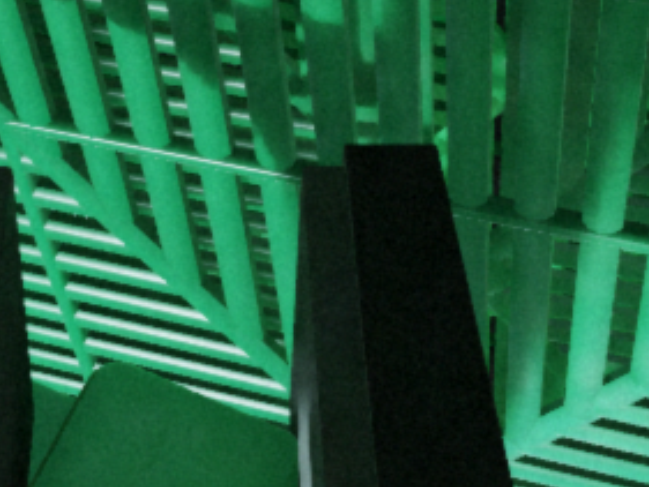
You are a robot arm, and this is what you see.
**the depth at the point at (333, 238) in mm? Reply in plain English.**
About 119 mm.

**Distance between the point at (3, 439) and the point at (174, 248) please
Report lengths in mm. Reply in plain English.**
About 82 mm apart.

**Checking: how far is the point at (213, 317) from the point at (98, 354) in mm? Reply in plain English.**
Estimated: 25 mm.

